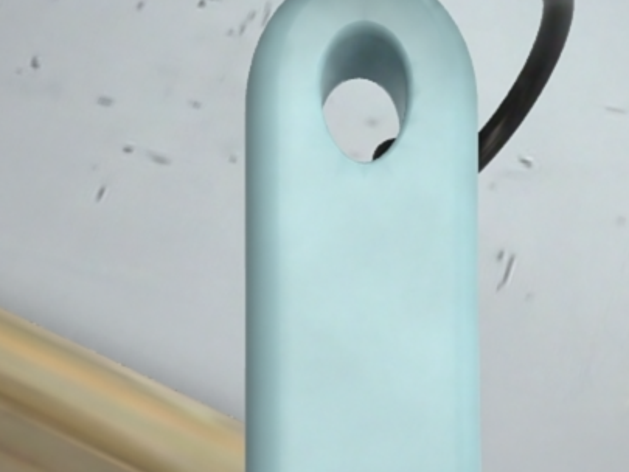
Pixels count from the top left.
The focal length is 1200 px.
farthest of the wooden hanging rack @ [114, 463] and the light blue spatula @ [398, 455] - the wooden hanging rack
depth of the spot at pixel [213, 413] - 431 millimetres
the light blue spatula @ [398, 455] / the wooden hanging rack @ [114, 463] distance - 335 millimetres
